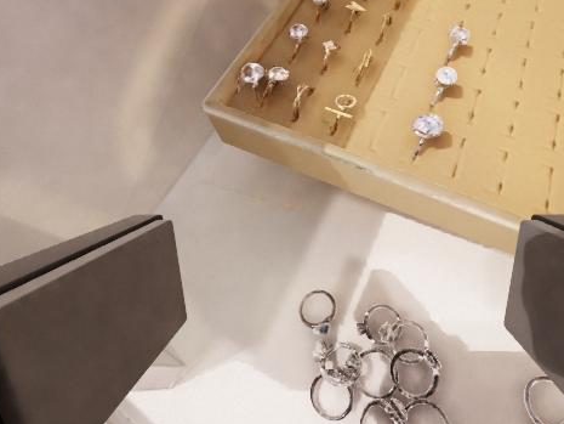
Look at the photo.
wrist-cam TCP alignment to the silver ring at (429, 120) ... 3.9 cm to the right, 3.7 cm up.
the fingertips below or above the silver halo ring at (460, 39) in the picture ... Below.
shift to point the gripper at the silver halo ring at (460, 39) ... 6.3 cm to the right, 8.0 cm up.
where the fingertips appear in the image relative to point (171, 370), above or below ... Above.
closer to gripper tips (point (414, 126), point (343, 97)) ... Point (414, 126).
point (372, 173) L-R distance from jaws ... 1.4 cm to the right.
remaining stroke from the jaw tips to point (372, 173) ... 6.0 cm.
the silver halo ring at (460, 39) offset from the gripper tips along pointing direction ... 11.0 cm.
